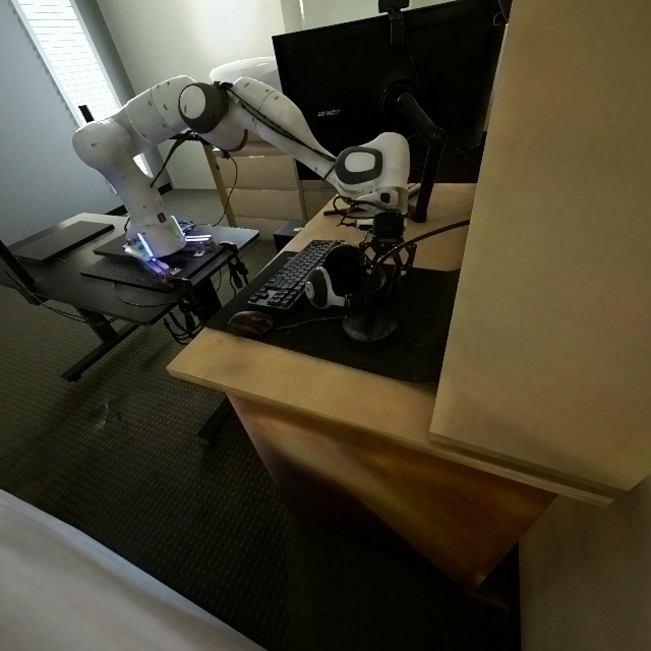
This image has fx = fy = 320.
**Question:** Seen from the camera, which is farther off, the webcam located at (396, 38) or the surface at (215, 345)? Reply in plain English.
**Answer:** the webcam located at (396, 38)

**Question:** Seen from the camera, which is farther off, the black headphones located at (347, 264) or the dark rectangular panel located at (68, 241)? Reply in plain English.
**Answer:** the dark rectangular panel

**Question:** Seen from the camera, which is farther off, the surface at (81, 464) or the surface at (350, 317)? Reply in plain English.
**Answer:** the surface at (81, 464)

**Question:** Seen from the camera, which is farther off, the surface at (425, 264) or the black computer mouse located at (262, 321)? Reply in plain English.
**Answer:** the surface at (425, 264)

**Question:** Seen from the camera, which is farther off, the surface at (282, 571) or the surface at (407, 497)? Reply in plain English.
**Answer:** the surface at (282, 571)

